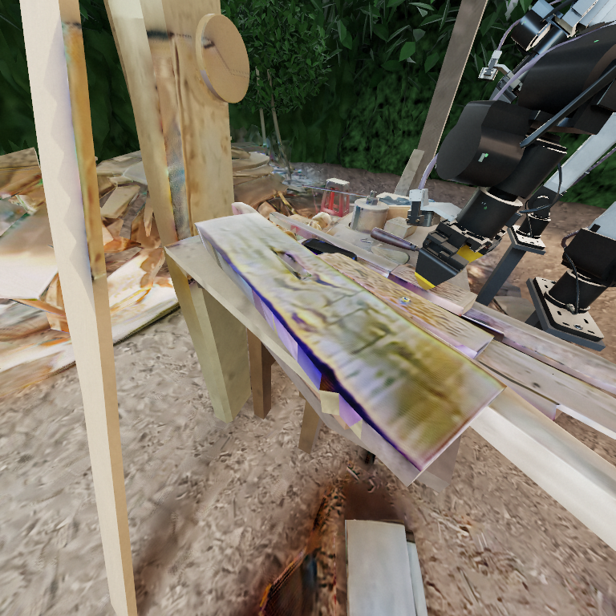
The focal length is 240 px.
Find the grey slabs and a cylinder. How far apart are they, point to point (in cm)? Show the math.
Grey slabs: at (390, 585), depth ≈ 64.8 cm
Cylinder: at (367, 209), depth ≈ 68.0 cm
Offset across the image ≈ 101.7 cm
Depth offset = 68.0 - 64.8 = 3.2 cm
Total distance = √(offset across the image² + depth offset²) = √(101.7² + 3.2²) = 101.8 cm
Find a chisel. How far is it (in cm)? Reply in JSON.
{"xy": [389, 238], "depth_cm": 64.9}
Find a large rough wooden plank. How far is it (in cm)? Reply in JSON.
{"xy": [365, 342], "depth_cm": 21.8}
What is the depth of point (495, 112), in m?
0.230
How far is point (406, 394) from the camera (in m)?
0.181
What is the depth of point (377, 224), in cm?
70.6
